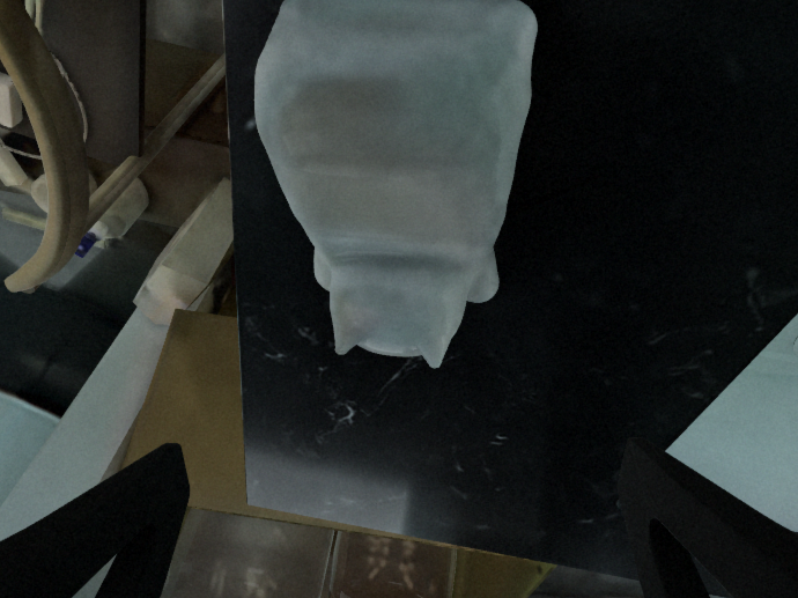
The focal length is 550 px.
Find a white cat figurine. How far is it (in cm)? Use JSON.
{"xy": [413, 189], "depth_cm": 17.0}
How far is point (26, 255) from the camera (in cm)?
112.5
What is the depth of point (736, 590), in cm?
7.4
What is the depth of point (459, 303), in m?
0.243
